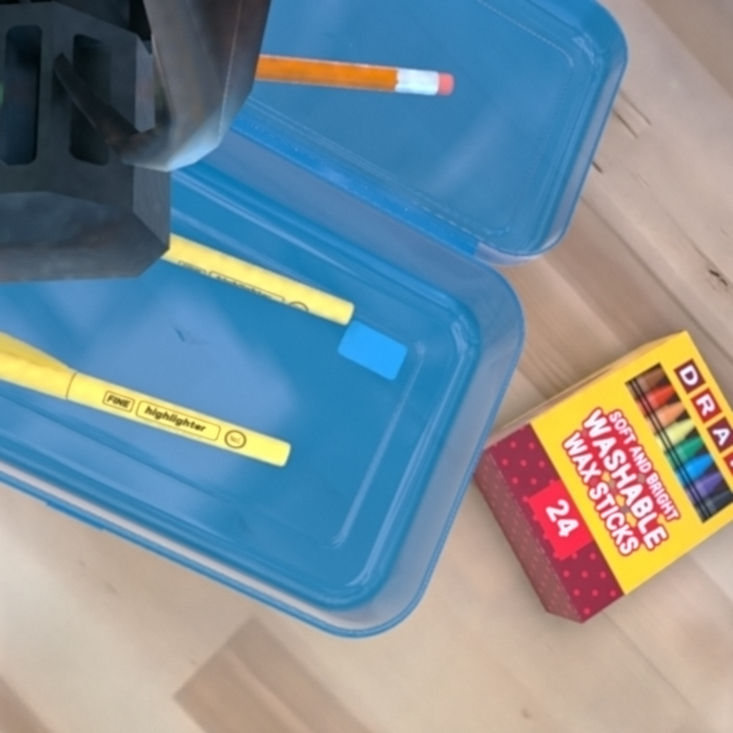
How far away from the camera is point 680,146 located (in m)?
0.344

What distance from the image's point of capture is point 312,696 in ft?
0.882

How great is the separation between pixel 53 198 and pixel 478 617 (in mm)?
232

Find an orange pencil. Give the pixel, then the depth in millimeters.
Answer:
[428, 80], 241 millimeters

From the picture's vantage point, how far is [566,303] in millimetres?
318

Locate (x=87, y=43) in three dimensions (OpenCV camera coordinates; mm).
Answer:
(-43, -50, 116)

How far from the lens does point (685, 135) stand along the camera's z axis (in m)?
0.346

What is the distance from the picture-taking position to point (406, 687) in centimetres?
27.6

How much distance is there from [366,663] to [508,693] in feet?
0.186

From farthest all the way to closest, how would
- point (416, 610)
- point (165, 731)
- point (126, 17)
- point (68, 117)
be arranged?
1. point (416, 610)
2. point (165, 731)
3. point (126, 17)
4. point (68, 117)

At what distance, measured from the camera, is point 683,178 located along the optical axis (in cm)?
34.2

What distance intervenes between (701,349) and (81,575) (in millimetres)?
266

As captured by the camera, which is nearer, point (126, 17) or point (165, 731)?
point (126, 17)

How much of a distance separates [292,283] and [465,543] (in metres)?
0.119

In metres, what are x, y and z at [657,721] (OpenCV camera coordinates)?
(0.114, 0.139, 0.296)

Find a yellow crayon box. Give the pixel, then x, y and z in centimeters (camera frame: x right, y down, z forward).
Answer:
(607,519), at (8.7, 5.5, 27.3)

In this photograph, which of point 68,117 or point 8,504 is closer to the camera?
point 68,117

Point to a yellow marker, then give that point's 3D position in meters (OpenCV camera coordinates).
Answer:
(101, 395), at (-0.090, 0.010, 0.256)

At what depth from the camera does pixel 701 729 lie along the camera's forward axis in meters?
0.299

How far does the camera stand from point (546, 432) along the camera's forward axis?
0.274m
